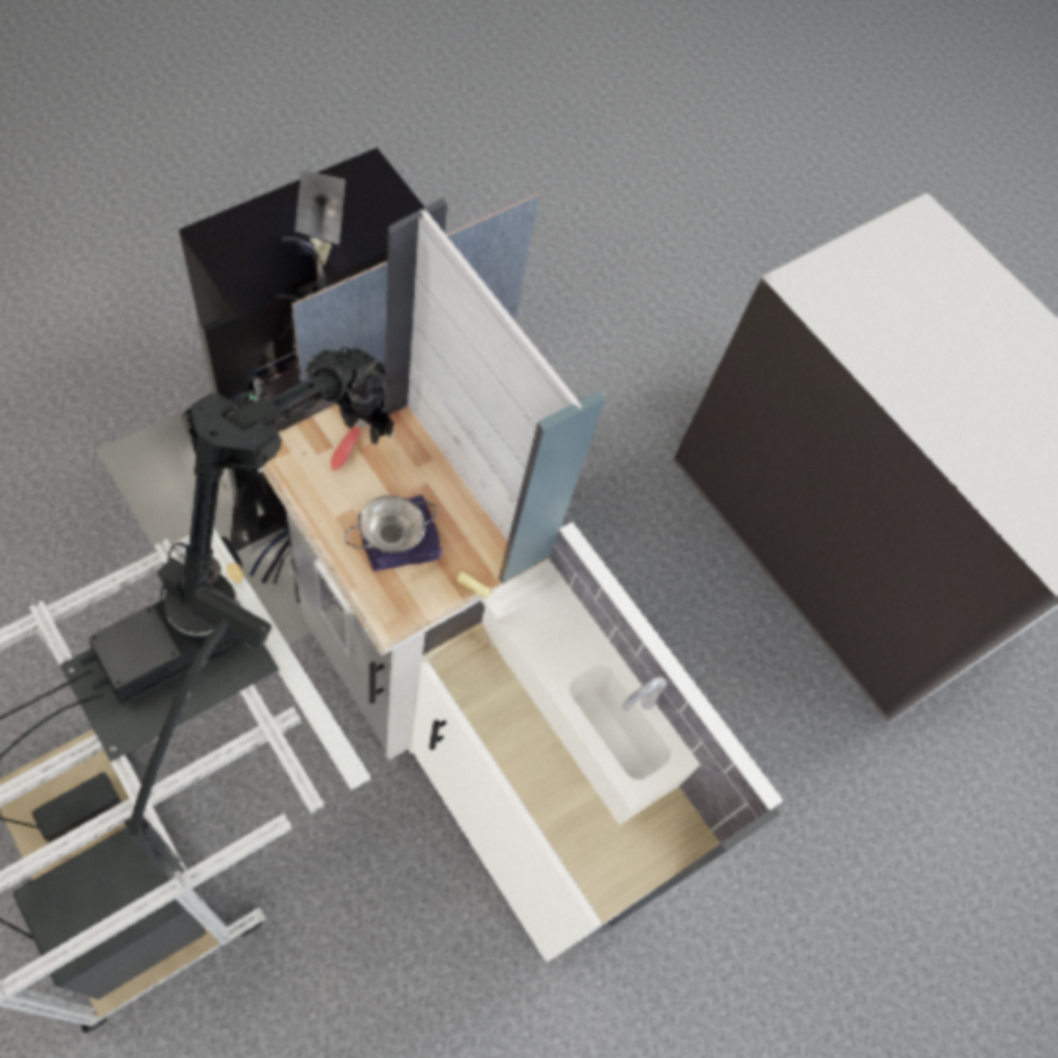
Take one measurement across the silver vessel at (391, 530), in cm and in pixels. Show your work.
Real size ~ 8.3 cm
Edges: (391, 496), (391, 551)
Size in pixels = 551 - 496 = 55 px
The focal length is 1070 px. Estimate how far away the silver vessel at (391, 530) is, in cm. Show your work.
Distance from the camera = focal length * real size / size in pixels = 1070 * 8.3 / 55 = 161.5 cm
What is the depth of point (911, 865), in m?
2.051
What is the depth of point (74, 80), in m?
2.780
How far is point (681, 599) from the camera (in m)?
2.258
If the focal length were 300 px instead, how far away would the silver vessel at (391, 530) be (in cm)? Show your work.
Distance from the camera = focal length * real size / size in pixels = 300 * 8.3 / 55 = 45.3 cm
